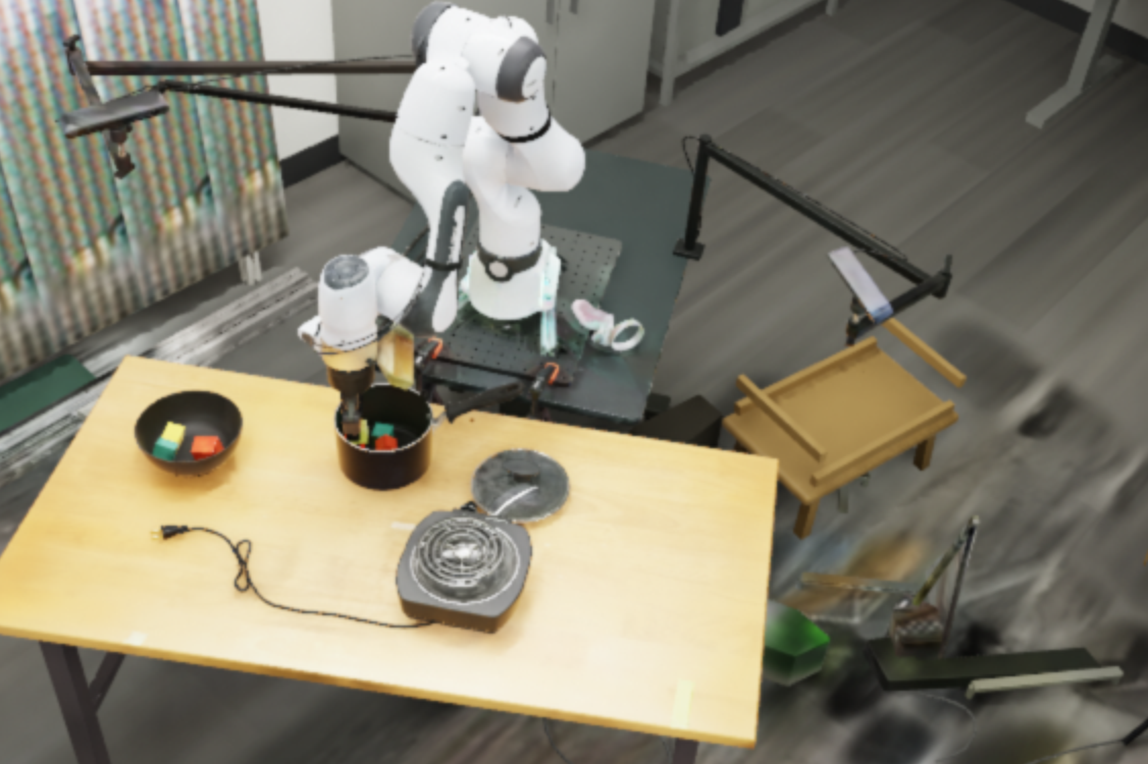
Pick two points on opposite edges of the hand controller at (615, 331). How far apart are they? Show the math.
True size ≈ 13.5 cm
Endpoints: (575, 315), (639, 341)
Size in the image = sqrt((639 - 575)^2 + (341 - 315)^2) = 69 px
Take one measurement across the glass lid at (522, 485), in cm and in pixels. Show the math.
True size ≈ 16.9 cm
Endpoints: (471, 485), (570, 485)
Size in the image = 570 - 471 = 99 px
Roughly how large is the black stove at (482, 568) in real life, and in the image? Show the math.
True size ≈ 20.1 cm
Endpoints: (403, 552), (528, 578)
Size in the image = sqrt((528 - 403)^2 + (578 - 552)^2) = 128 px
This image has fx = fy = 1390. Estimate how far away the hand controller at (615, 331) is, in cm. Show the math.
Distance from the camera = focal length * true size / size in the image = 1390 * 13.5 / 69 = 272.0 cm
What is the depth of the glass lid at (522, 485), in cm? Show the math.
Distance from the camera = focal length * true size / size in the image = 1390 * 16.9 / 99 = 237.3 cm
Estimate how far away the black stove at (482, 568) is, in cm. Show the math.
Distance from the camera = focal length * true size / size in the image = 1390 * 20.1 / 128 = 218.3 cm
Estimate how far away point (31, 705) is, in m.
2.793
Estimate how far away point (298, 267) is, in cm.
388.7
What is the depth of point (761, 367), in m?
3.832
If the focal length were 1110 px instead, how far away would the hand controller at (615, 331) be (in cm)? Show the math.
Distance from the camera = focal length * true size / size in the image = 1110 * 13.5 / 69 = 217.2 cm
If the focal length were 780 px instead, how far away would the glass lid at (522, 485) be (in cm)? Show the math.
Distance from the camera = focal length * true size / size in the image = 780 * 16.9 / 99 = 133.2 cm
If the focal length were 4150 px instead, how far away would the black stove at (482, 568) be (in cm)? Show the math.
Distance from the camera = focal length * true size / size in the image = 4150 * 20.1 / 128 = 651.7 cm
